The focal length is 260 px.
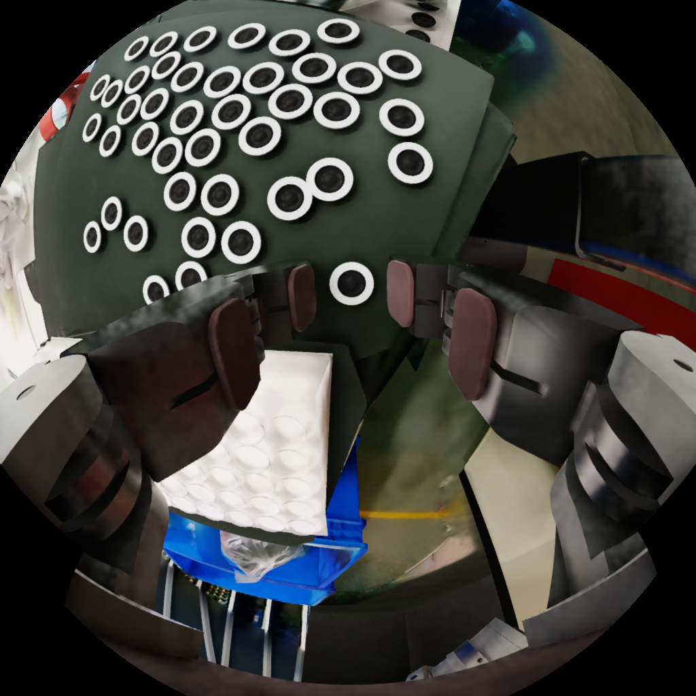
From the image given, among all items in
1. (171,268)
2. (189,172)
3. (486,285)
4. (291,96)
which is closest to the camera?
(486,285)

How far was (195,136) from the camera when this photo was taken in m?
0.109

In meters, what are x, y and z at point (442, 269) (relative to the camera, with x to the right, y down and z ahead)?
(0.038, -0.032, 0.100)

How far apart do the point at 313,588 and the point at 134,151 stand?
931mm

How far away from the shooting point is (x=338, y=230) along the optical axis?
5.83 inches

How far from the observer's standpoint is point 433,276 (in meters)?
0.102

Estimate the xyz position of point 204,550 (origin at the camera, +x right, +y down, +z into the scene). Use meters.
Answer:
(-0.402, 0.567, 0.506)

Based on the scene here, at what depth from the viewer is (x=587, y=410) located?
0.118 feet

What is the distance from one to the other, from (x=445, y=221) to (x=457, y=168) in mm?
37

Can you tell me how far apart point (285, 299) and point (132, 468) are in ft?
0.288

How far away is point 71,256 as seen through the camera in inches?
5.46

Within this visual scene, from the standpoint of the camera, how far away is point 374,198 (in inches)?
5.48

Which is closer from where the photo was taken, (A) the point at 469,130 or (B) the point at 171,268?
(A) the point at 469,130

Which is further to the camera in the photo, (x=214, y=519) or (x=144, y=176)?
(x=214, y=519)

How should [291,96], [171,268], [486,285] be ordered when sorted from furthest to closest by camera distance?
[171,268] → [291,96] → [486,285]

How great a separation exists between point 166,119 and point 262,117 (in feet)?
0.268

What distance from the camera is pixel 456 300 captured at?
73mm

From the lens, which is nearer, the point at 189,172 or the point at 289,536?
the point at 189,172

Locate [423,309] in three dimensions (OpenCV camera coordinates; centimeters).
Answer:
(3.2, -1.6, 11.0)

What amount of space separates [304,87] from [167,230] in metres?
0.131

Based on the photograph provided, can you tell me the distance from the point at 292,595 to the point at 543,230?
1340 mm

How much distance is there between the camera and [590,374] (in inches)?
1.44

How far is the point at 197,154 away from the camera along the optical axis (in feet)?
0.382
